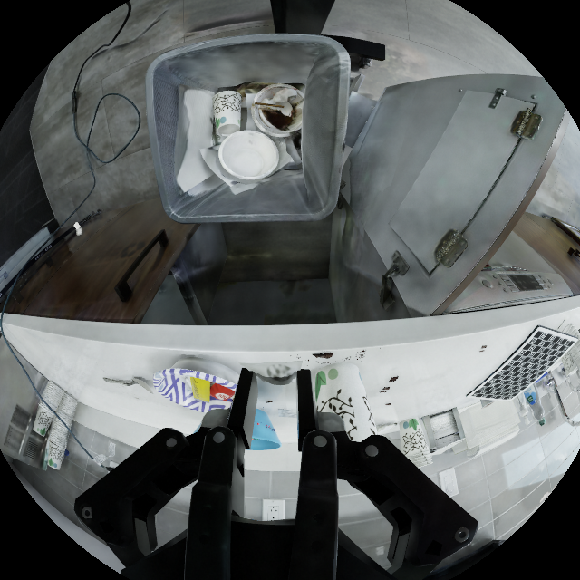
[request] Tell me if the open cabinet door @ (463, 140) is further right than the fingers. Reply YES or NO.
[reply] YES.
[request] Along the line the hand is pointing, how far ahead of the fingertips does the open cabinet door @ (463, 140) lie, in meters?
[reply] 0.227 m.
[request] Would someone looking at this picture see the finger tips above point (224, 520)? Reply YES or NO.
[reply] YES.
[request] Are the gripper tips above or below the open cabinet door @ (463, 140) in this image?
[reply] Below.
